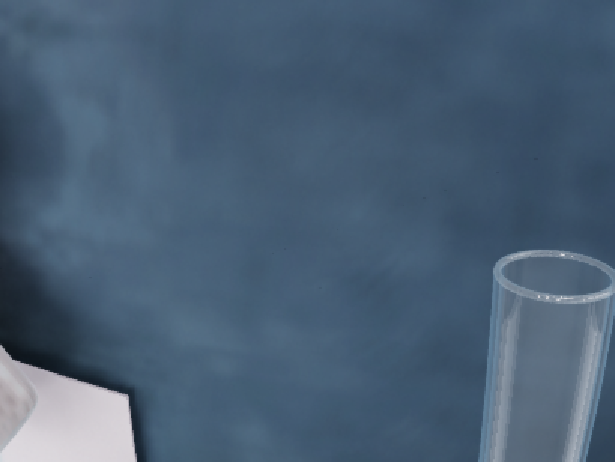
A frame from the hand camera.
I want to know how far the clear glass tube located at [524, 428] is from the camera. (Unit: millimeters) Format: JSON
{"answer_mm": 83}
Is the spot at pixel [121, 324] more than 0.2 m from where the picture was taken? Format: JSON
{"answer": false}
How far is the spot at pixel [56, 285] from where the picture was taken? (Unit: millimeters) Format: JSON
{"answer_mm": 111}
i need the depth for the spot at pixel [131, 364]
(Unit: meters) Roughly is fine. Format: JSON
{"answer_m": 0.11}
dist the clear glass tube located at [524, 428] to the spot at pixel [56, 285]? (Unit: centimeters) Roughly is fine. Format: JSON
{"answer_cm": 9}
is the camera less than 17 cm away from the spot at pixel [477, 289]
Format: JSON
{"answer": true}
